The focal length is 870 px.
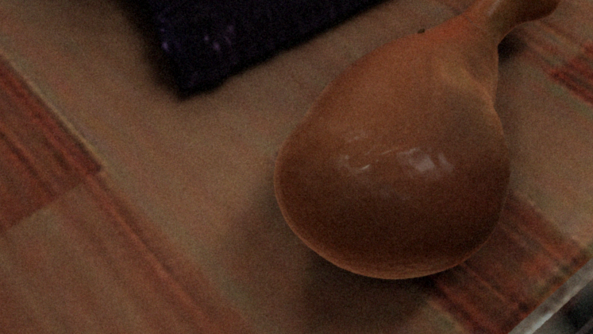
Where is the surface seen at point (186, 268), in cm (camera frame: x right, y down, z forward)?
(-2.3, 2.1, 17.9)

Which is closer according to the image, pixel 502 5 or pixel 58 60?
pixel 502 5

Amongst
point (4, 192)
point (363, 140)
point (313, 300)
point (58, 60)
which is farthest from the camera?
point (58, 60)

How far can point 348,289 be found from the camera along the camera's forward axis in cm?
17.3

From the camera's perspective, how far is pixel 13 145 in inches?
7.95

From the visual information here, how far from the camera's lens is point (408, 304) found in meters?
0.170

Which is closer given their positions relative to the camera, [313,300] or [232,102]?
[313,300]

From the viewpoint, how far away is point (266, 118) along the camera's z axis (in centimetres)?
20.2

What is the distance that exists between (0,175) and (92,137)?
0.022 metres

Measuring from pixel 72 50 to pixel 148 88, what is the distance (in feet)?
0.083

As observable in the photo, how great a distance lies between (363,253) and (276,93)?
0.225 ft

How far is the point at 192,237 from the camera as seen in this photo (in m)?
0.183

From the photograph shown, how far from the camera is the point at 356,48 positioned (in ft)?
0.700

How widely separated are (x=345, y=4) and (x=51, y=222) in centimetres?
8.7

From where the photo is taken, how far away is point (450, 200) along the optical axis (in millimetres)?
142

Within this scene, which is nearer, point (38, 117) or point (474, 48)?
point (474, 48)

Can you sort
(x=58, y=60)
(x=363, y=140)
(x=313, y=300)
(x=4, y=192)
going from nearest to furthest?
(x=363, y=140) < (x=313, y=300) < (x=4, y=192) < (x=58, y=60)

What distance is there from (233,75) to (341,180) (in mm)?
76

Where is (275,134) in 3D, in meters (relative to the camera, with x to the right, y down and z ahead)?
(-0.005, -0.007, 0.199)

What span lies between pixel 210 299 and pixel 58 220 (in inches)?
1.57

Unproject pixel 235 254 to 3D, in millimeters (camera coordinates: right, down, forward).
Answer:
(-13, 18, 180)

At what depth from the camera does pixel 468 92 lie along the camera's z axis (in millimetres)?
159

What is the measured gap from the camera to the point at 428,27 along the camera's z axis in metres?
0.216
